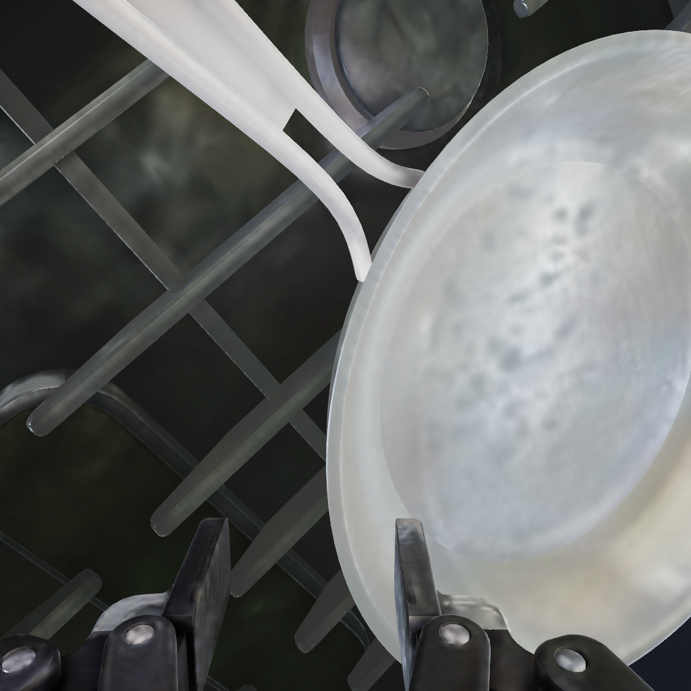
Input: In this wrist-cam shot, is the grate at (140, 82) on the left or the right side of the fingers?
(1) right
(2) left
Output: (2)
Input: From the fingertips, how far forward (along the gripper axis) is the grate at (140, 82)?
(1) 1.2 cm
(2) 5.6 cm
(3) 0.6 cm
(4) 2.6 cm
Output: (2)
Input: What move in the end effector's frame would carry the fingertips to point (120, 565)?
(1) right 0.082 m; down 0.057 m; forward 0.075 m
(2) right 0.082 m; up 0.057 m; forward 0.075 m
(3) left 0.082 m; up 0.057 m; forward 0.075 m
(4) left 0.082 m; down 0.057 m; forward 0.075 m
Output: (4)
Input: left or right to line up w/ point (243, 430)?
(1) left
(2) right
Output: (1)
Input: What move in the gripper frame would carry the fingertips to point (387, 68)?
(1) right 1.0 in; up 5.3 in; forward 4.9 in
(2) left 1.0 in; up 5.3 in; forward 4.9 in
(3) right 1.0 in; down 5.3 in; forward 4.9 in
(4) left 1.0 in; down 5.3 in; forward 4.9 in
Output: (1)
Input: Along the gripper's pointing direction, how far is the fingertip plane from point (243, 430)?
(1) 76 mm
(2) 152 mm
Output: (1)
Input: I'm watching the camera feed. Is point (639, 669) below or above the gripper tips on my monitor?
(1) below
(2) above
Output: (1)
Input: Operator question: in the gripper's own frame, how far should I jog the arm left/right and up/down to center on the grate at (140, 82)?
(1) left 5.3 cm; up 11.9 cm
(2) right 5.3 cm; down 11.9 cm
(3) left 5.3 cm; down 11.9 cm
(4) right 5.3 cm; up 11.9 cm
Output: (1)
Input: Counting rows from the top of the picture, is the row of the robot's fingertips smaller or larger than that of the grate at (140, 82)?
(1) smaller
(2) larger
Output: (2)
